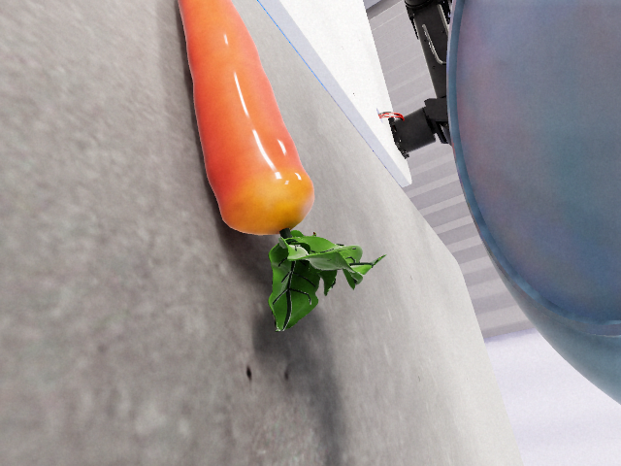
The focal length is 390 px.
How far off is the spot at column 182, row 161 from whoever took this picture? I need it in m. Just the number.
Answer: 0.148
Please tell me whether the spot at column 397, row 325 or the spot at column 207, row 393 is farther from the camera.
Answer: spot at column 397, row 325
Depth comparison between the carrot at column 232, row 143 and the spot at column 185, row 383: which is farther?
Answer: carrot at column 232, row 143
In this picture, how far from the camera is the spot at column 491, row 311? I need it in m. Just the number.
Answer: 1.465
